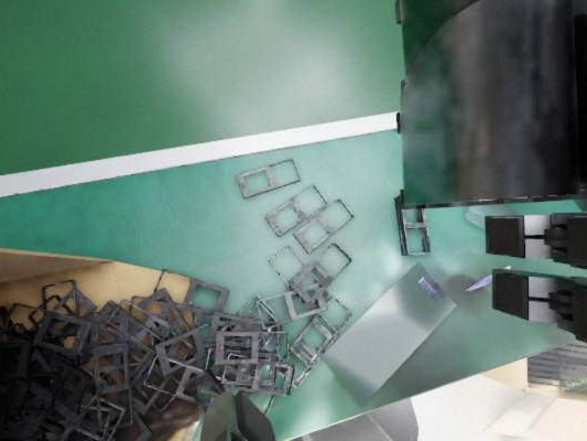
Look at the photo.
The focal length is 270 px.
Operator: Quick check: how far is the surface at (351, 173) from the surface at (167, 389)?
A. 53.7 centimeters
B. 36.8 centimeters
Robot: A
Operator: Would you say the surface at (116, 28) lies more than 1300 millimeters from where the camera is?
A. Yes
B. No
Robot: B
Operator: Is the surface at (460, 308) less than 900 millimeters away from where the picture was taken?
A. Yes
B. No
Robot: A
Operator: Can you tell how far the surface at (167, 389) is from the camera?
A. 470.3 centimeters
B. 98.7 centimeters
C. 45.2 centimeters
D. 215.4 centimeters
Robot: C
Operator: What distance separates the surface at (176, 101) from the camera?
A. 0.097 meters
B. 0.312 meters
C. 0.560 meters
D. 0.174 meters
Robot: C
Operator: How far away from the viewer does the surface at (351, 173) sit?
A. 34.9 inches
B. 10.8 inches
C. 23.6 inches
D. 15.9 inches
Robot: C
